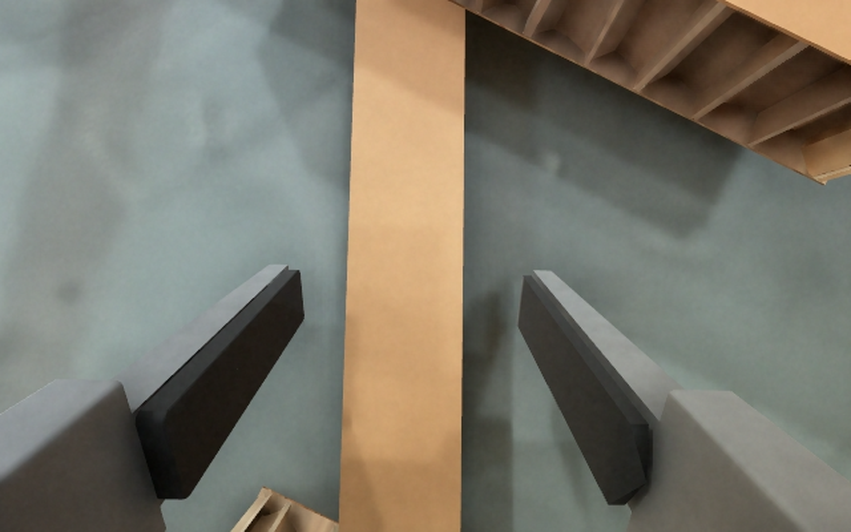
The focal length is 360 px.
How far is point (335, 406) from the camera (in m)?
0.103
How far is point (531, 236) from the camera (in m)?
0.108
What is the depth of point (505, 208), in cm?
10.8
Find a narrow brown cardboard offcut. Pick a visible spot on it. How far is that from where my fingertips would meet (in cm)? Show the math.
Where the fingertips would meet: pixel (410, 296), depth ≈ 8.2 cm
Narrow brown cardboard offcut: pixel (384, 230), depth ≈ 8.1 cm
Ahead = object depth - fingertip depth = 8.1 - 8.2 = -0.1 cm
Right of the fingertips ≈ -0.6 cm
Down from the fingertips ≈ -1.5 cm
Distance = √(ahead² + right² + down²) = √((-0.1)² + (-0.6)² + (-1.5)²) = 1.6 cm
